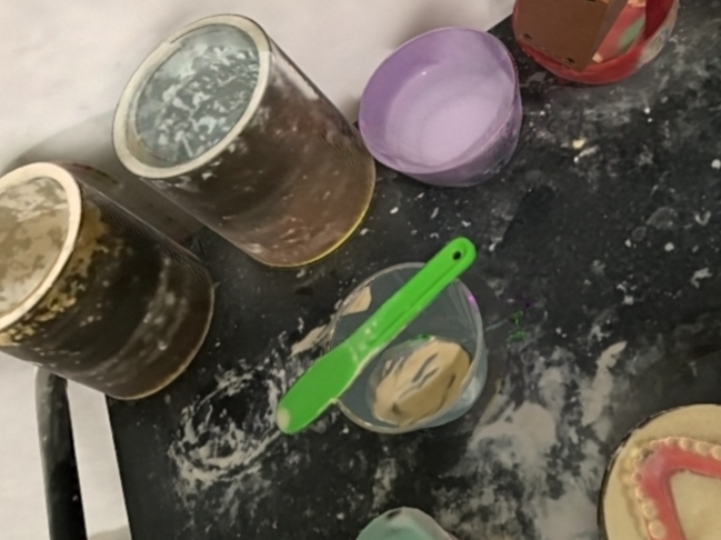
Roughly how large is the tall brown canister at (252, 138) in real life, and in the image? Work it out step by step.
Physical size ≈ 18.3 cm
Endpoints: (141, 62), (364, 215)
Size in pixels = √((364 − 141)² + (215 − 62)²) = 270 px
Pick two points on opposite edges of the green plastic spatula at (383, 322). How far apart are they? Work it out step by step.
Physical size ≈ 15.1 cm
Endpoints: (279, 427), (467, 239)
Size in pixels = √((467 − 279)² + (427 − 239)²) = 266 px
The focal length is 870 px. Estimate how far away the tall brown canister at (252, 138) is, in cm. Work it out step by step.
Distance = focal length × physical size ÷ size in pixels = 870 × 18.3 ÷ 270 = 59.0 cm
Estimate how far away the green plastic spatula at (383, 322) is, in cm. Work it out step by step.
Distance = focal length × physical size ÷ size in pixels = 870 × 15.1 ÷ 266 = 49.4 cm
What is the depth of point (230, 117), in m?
0.655
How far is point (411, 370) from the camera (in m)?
0.535
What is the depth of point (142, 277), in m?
0.576
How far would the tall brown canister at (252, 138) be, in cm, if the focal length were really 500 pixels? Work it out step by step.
Distance = focal length × physical size ÷ size in pixels = 500 × 18.3 ÷ 270 = 33.9 cm
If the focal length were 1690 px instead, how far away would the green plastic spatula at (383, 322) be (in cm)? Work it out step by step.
Distance = focal length × physical size ÷ size in pixels = 1690 × 15.1 ÷ 266 = 95.9 cm
